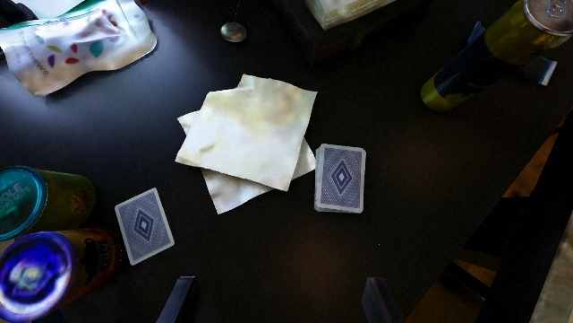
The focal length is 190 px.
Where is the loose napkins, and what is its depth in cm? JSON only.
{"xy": [258, 119], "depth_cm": 29.2}
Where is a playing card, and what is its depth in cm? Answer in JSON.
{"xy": [140, 228], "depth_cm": 27.4}
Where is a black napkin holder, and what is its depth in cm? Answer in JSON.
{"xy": [385, 21], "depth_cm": 30.8}
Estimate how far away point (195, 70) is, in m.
0.329
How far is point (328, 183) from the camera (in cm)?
26.9
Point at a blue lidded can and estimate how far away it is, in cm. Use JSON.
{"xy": [107, 255], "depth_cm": 24.8}
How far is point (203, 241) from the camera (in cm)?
27.0
